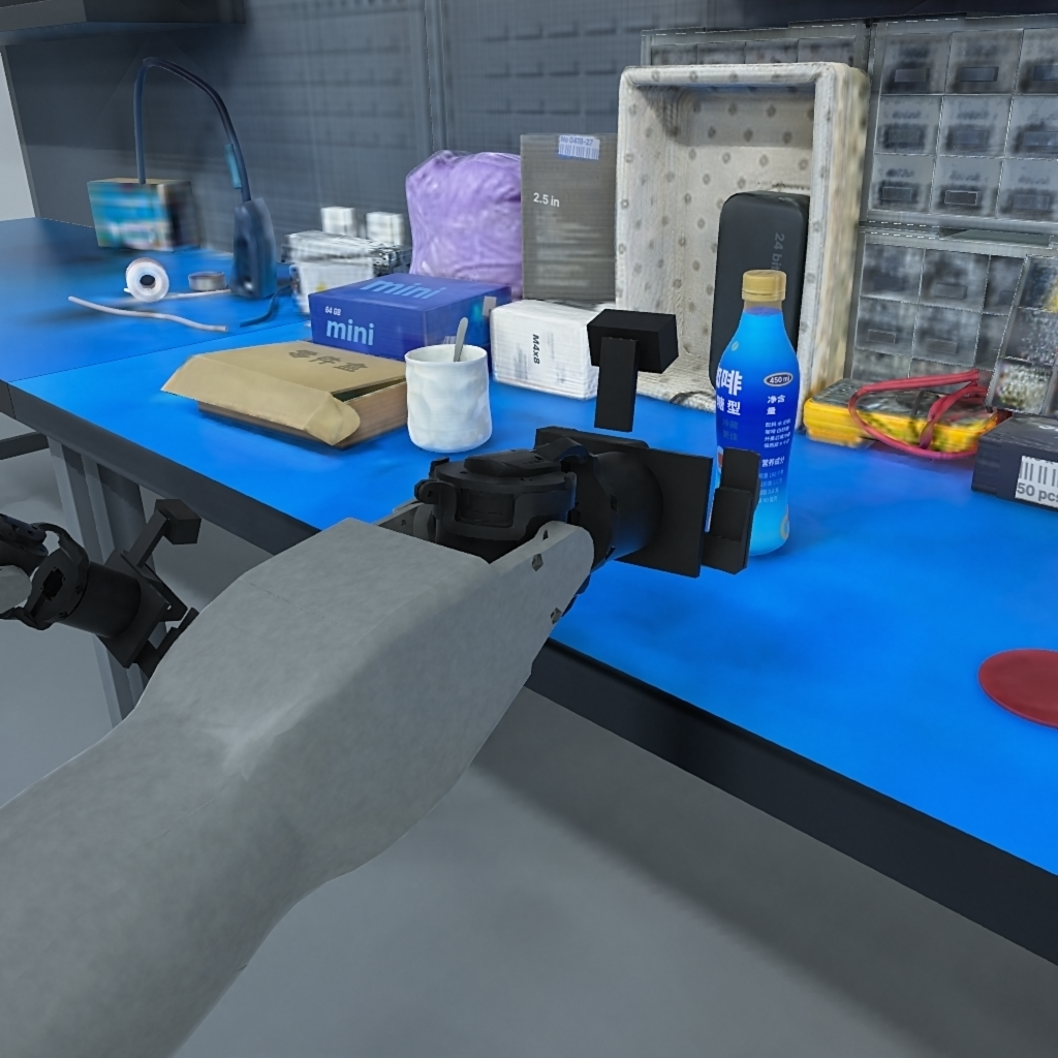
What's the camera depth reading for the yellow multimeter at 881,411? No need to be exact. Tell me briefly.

39 inches from the camera.

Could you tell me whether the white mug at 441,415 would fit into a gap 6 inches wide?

yes

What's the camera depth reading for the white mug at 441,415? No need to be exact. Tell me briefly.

Depth: 40 inches.

